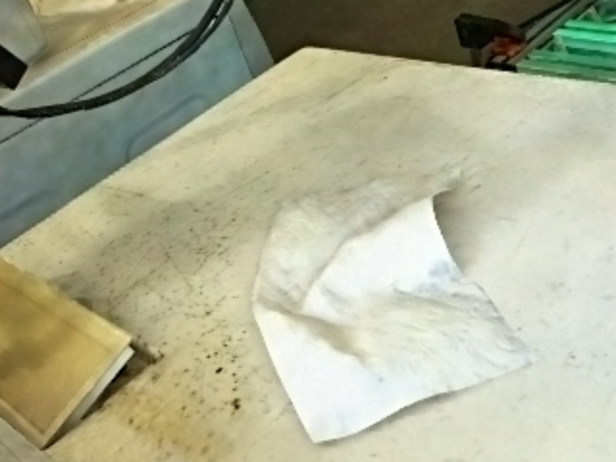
What's the depth to the point at (170, 116)? -> about 1030 mm
How far from the camera would you say the white cloth @ (378, 276) is? -> about 611 mm
Along the optical axis, what's the offset from the point at (114, 428) to the point at (25, 197)? -> about 351 mm
Tell me the distance between the camera and the point at (205, 451). -> about 550 mm
